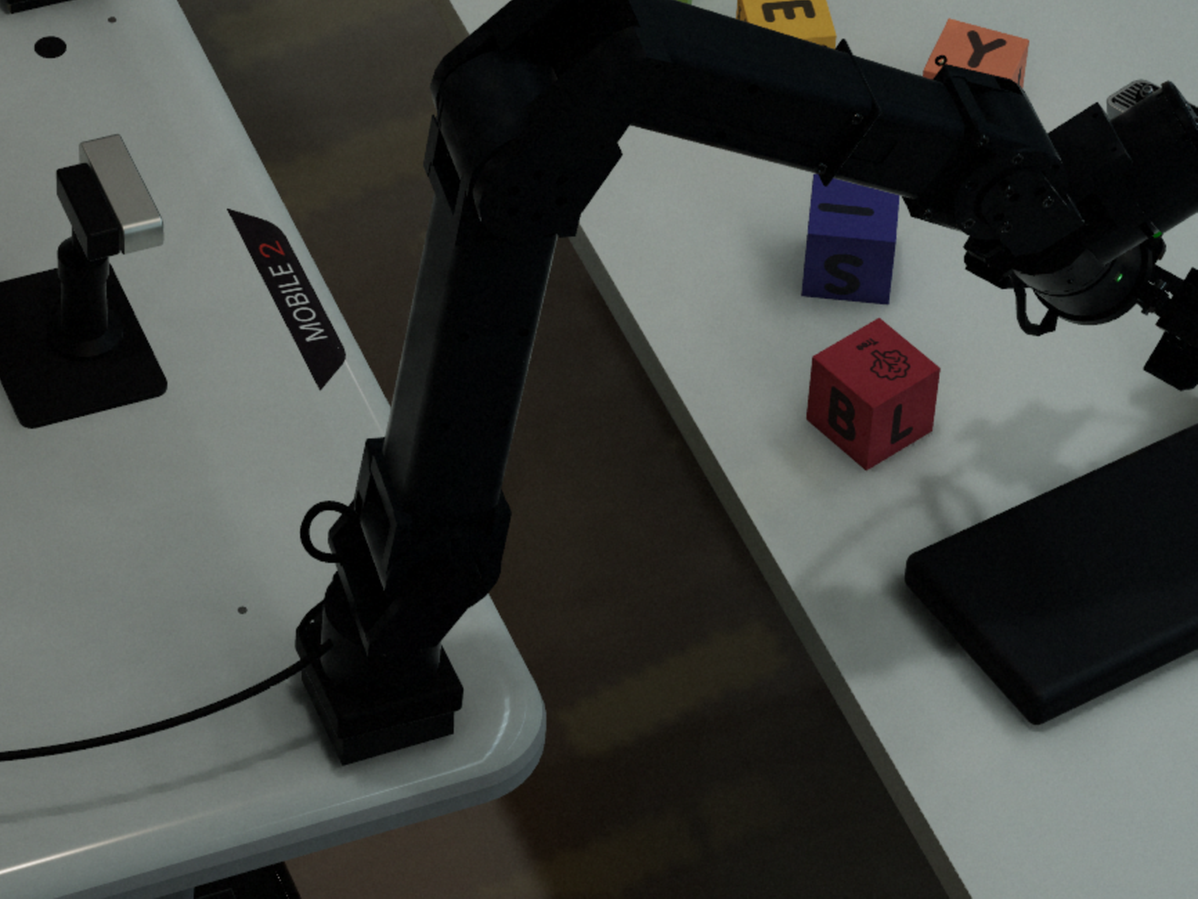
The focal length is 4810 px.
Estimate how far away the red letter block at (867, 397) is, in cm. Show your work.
Physical size ≈ 6.9 cm
Edges: (831, 441), (913, 345)
Size in the image = √((913 - 831)² + (441 - 345)²) = 126 px
Distance from the camera = focal length × physical size / size in the image = 4810 × 6.9 / 126 = 263.4 cm
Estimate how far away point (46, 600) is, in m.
2.518
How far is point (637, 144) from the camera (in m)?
2.789
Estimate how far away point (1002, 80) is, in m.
2.328
